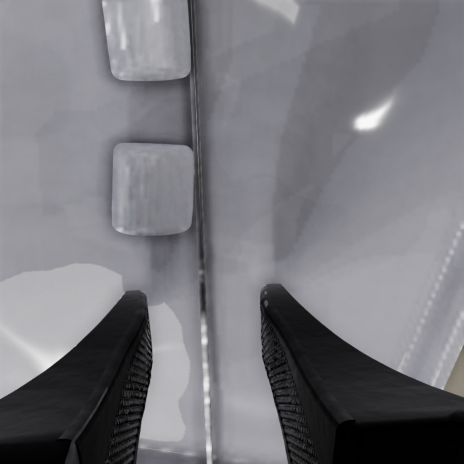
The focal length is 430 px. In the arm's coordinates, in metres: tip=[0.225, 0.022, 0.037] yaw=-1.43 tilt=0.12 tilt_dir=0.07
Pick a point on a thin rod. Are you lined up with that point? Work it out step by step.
Thin rod: at (201, 271)
Going straight down, the gripper lands at: (204, 302)
Error right in the image ≈ -0.001 m
Error up in the image ≈ 0.010 m
Image right, in the arm's axes = (cos(yaw), sin(yaw)) = (cos(-1.43), sin(-1.43)) = (0.140, -0.990)
Image up, in the arm's axes = (-sin(yaw), cos(yaw)) = (0.990, 0.140)
Move = error right × image right + error up × image up = -0.001 × (0.140, -0.990) + 0.010 × (0.990, 0.140) = (0.010, 0.002) m
Goal = tip + move = (0.225, 0.022) + (0.010, 0.002) = (0.235, 0.024) m
Length of the move = √(0.010² + 0.002²) = 0.010 m
Lined up (within 0.02 m)? 0.010 < 0.02, so yes
